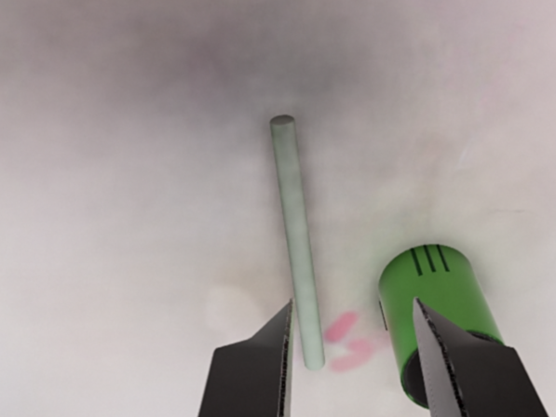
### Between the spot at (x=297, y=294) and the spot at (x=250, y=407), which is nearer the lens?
the spot at (x=250, y=407)

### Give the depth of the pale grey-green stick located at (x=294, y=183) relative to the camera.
around 25 centimeters

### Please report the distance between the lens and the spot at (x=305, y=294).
around 28 centimeters

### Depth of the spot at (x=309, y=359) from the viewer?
around 29 centimeters

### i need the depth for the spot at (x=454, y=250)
around 28 centimeters

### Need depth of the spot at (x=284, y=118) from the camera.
around 24 centimeters

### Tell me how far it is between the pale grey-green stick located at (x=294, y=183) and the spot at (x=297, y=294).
around 5 centimeters

